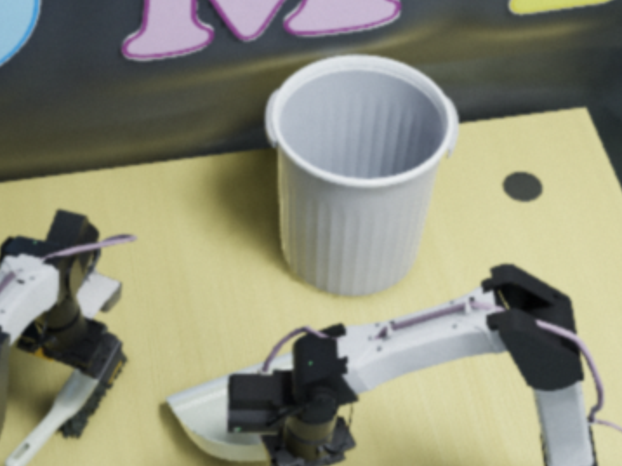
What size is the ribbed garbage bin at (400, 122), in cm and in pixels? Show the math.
Actual size ~ 32.8 cm
Opposite edges: (361, 55), (361, 295)
Size in the image = 295 - 55 = 240 px
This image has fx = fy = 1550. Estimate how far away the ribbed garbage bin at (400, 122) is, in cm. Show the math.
Distance = focal length * actual size / size in the image = 1550 * 32.8 / 240 = 211.8 cm
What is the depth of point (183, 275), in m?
2.202
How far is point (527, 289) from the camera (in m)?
1.629
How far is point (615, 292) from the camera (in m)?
2.207
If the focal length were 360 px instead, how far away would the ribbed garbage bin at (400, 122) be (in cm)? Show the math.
Distance = focal length * actual size / size in the image = 360 * 32.8 / 240 = 49.2 cm
